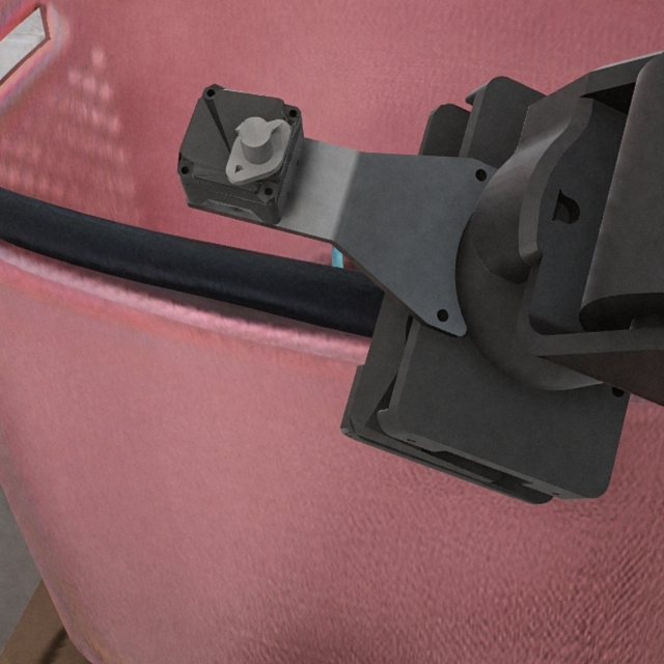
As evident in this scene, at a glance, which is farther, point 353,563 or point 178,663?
point 178,663

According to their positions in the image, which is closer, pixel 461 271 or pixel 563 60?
pixel 461 271

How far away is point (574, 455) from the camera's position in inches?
14.74

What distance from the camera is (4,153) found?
685 mm

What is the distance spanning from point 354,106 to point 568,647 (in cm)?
32.5

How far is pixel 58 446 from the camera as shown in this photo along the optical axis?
2.007ft

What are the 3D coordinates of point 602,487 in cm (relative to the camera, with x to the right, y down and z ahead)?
(7.2, 4.1, 37.6)

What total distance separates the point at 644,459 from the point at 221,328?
0.153 meters

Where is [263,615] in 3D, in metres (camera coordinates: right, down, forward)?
(-0.031, 0.128, 0.635)

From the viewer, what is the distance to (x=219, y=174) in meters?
0.337

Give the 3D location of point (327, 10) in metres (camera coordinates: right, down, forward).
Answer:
(-0.002, -0.168, 0.738)

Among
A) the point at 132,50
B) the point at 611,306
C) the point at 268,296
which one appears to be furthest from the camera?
the point at 132,50

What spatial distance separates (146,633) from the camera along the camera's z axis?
0.698m

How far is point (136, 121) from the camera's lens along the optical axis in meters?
0.782

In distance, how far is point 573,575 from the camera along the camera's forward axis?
54.7 cm

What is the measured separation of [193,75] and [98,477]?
0.266 metres

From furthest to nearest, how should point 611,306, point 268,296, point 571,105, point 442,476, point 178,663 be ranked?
point 178,663
point 442,476
point 268,296
point 571,105
point 611,306

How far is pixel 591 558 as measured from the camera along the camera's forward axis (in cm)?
53.6

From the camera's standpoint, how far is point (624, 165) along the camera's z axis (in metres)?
0.301

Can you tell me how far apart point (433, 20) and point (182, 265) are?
30.1cm

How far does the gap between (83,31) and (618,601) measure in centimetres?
39.5

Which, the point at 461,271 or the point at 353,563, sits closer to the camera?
the point at 461,271

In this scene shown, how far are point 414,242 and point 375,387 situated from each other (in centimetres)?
4.3
